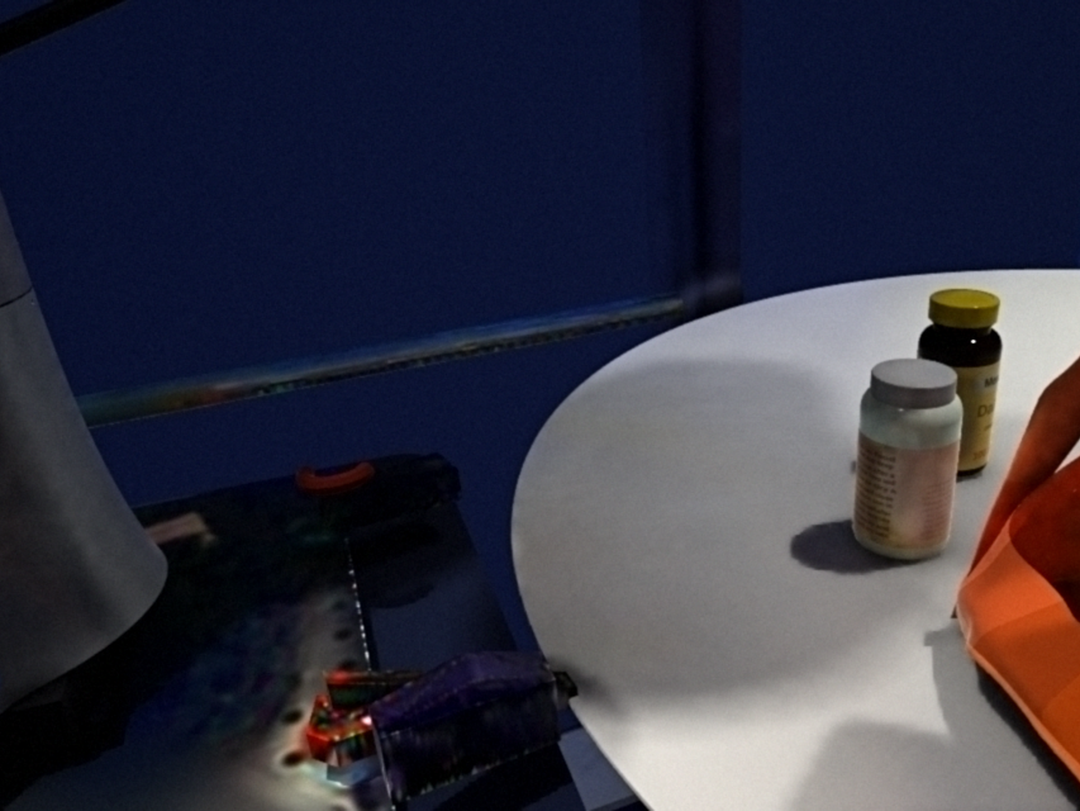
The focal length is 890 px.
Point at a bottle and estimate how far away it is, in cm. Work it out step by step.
Location: (885, 493)
Endpoints: (855, 471), (955, 478)
Size in pixels = √((955 - 855)² + (478 - 471)²) = 100 px
Actual size ≈ 5.0 cm
Depth = focal length × actual size / size in pixels = 890 × 5.0 / 100 = 44.5 cm
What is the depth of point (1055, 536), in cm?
43.3
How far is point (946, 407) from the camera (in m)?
0.44
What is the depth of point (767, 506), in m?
0.53
